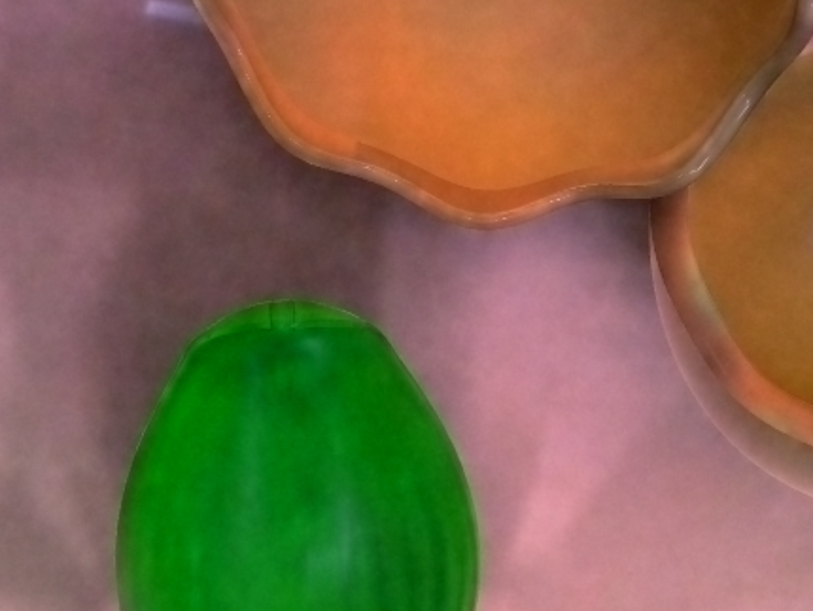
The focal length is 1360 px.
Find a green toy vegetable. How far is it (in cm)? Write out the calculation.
Location: (242, 464)
Endpoints: (115, 566), (480, 566)
Size in pixels = 480 - 115 = 365 px
Physical size ≈ 3.4 cm
Distance = focal length · physical size / size in pixels = 1360 · 3.4 / 365 = 12.7 cm
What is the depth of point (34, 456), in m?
0.145
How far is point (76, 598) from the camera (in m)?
0.155
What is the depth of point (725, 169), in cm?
12.5
